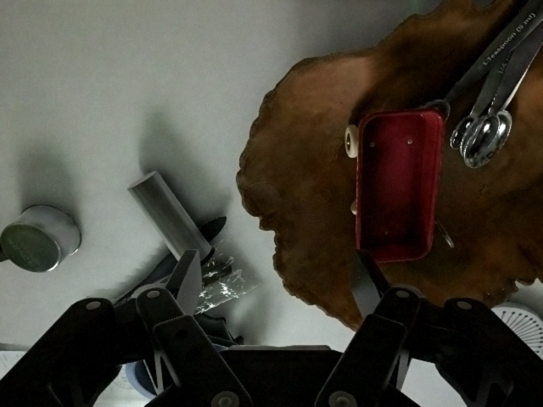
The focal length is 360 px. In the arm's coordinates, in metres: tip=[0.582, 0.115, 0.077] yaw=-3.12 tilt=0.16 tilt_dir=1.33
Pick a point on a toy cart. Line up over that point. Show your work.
Toy cart: pixel (401, 224)
Spot straight below the gripper: (279, 192)
Error right in the image ≈ 0.087 m
Error up in the image ≈ -0.021 m
Image right, in the arm's axes = (cos(yaw), sin(yaw)) = (cos(-3.12), sin(-3.12)) = (-1.000, -0.022)
Image up, in the arm's axes = (-sin(yaw), cos(yaw)) = (0.022, -1.000)
Move = error right × image right + error up × image up = 0.087 × (-1.000, -0.022) + (-0.021) × (0.022, -1.000) = (-0.087, 0.019) m
New position = tip + move = (0.582, 0.115) + (-0.087, 0.019) = (0.495, 0.134) m
Distance to move = √((-0.087)² + 0.019²) = 0.089 m
Lined up to begin with (within 0.02 m)? 0.089 ≥ 0.02, so no
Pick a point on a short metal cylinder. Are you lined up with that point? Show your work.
Short metal cylinder: pixel (39, 232)
Spot straight below the gripper: (279, 192)
Error right in the image ≈ -0.190 m
Error up in the image ≈ -0.044 m
Image right, in the arm's axes = (cos(yaw), sin(yaw)) = (cos(-3.12), sin(-3.12)) = (-1.000, -0.022)
Image up, in the arm's axes = (-sin(yaw), cos(yaw)) = (0.022, -1.000)
Move = error right × image right + error up × image up = -0.190 × (-1.000, -0.022) + (-0.044) × (0.022, -1.000) = (0.189, 0.048) m
New position = tip + move = (0.582, 0.115) + (0.189, 0.048) = (0.771, 0.163) m
Distance to move = √(0.189² + 0.048²) = 0.195 m
Lined up (within 0.02 m)? 0.195 ≥ 0.02, so no
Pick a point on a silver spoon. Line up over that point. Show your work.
Silver spoon: pixel (523, 46)
Spot straight below the gripper: (279, 192)
Error right in the image ≈ 0.136 m
Error up in the image ≈ 0.093 m
Image right, in the arm's axes = (cos(yaw), sin(yaw)) = (cos(-3.12), sin(-3.12)) = (-1.000, -0.022)
Image up, in the arm's axes = (-sin(yaw), cos(yaw)) = (0.022, -1.000)
Move = error right × image right + error up × image up = 0.136 × (-1.000, -0.022) + 0.093 × (0.022, -1.000) = (-0.134, -0.096) m
New position = tip + move = (0.582, 0.115) + (-0.134, -0.096) = (0.448, 0.019) m
Distance to move = √((-0.134)² + (-0.096)²) = 0.165 m
Lined up to begin with (within 0.02 m)? 0.165 ≥ 0.02, so no
